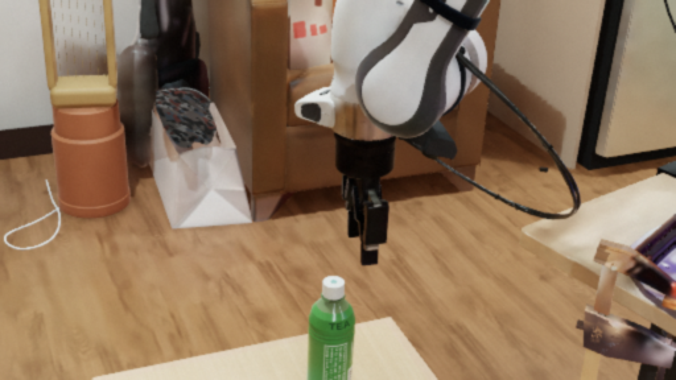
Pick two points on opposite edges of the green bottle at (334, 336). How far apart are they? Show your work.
Actual size ≈ 6.3 cm
Opposite edges: (307, 336), (353, 337)
Size in pixels = √((353 - 307)² + (337 - 336)²) = 46 px
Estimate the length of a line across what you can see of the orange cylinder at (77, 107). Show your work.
Actual size ≈ 18.2 cm
Opposite edges: (52, 110), (118, 104)
Size in pixels = √((118 - 52)² + (110 - 104)²) = 66 px
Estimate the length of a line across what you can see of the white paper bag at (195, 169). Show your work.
Actual size ≈ 44.4 cm
Opposite edges: (178, 88), (208, 225)
Size in pixels = √((208 - 178)² + (225 - 88)²) = 140 px
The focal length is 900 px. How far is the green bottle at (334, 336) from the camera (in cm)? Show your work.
Depth = focal length × actual size / size in pixels = 900 × 6.3 / 46 = 123.3 cm
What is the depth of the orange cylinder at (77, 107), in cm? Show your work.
Depth = focal length × actual size / size in pixels = 900 × 18.2 / 66 = 248.2 cm
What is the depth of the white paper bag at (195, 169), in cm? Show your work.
Depth = focal length × actual size / size in pixels = 900 × 44.4 / 140 = 285.4 cm
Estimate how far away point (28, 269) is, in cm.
240.8
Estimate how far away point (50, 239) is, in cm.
252.2
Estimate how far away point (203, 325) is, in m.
2.221
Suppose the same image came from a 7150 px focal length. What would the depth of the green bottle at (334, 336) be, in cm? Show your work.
Depth = focal length × actual size / size in pixels = 7150 × 6.3 / 46 = 979.2 cm
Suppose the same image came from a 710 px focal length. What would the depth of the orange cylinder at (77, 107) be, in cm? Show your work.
Depth = focal length × actual size / size in pixels = 710 × 18.2 / 66 = 195.8 cm
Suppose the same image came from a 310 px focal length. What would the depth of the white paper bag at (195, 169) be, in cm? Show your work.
Depth = focal length × actual size / size in pixels = 310 × 44.4 / 140 = 98.3 cm
